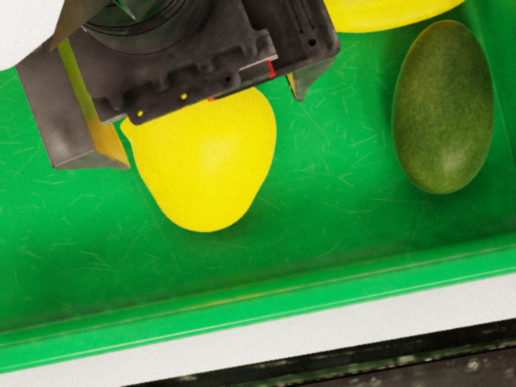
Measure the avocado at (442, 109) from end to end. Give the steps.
Real size ≈ 9.8 cm
Edge pixels: (442, 20), (442, 194)
Apparent size = 194 - 20 = 174 px
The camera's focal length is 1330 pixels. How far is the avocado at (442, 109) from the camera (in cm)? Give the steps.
Distance = focal length × real size / apparent size = 1330 × 9.8 / 174 = 74.9 cm
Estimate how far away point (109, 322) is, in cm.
68.4
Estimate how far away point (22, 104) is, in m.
0.760
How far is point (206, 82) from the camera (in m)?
0.561
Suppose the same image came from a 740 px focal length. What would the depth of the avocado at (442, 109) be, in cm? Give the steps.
Distance = focal length × real size / apparent size = 740 × 9.8 / 174 = 41.7 cm
